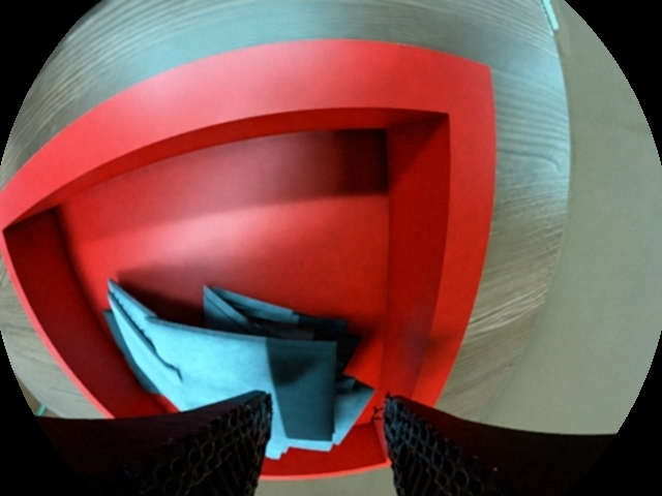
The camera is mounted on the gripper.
From the viewpoint of this photo, the folded cloth at pixel (264, 362) is 3.1 inches away.
From the camera, point (553, 267) is more distant than point (565, 211) by 1.0 inches.
Going straight from point (269, 239) to the folded cloth at pixel (264, 362) covers 2.7 inches.
Point (294, 261) is at a depth of 5.3 inches.
Between point (454, 255) and point (100, 196), the distance is 8.0 inches.
The camera is separated from point (269, 239) by 5.1 inches.
The picture puts point (454, 255) at a depth of 3.1 inches.
